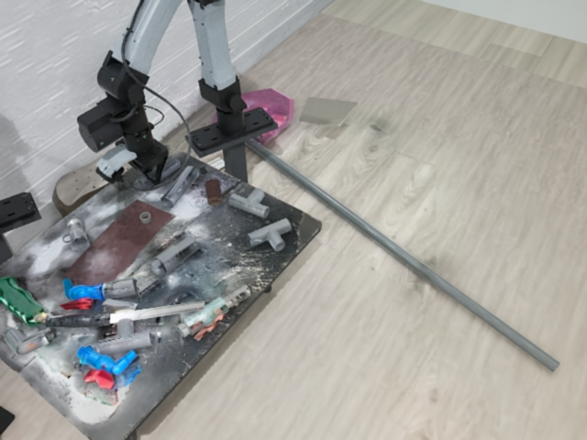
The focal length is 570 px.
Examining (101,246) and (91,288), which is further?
(101,246)

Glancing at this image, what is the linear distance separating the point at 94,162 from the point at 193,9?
0.615 meters

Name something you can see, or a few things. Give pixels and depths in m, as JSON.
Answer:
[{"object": "saw", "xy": [132, 314], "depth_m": 0.998}, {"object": "blue valve fitting", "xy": [118, 290], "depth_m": 1.025}, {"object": "long grey pipe", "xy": [276, 161], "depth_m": 1.642}, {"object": "reddish-brown flat sheet", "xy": [98, 261], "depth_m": 1.102}, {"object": "grey coupling", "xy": [165, 263], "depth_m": 1.060}]

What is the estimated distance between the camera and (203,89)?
125.0 cm

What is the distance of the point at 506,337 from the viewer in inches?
49.47

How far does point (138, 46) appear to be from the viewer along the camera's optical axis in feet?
3.327

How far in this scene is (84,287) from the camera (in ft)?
3.373

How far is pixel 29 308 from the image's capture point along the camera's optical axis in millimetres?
1007

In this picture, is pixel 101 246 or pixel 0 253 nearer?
pixel 101 246

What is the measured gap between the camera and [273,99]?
1.816 meters

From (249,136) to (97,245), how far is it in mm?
438

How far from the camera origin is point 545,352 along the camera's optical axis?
121.4cm

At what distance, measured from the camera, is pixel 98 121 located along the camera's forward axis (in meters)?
1.038

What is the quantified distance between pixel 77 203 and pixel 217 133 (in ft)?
1.275

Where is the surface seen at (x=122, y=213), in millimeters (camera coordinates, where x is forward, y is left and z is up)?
(1189, 358, 14)

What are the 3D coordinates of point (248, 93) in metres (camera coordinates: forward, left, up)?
(1.843, 0.147, 0.412)

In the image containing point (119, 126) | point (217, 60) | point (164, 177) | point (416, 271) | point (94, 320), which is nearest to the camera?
point (94, 320)

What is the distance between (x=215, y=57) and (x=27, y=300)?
0.592 metres
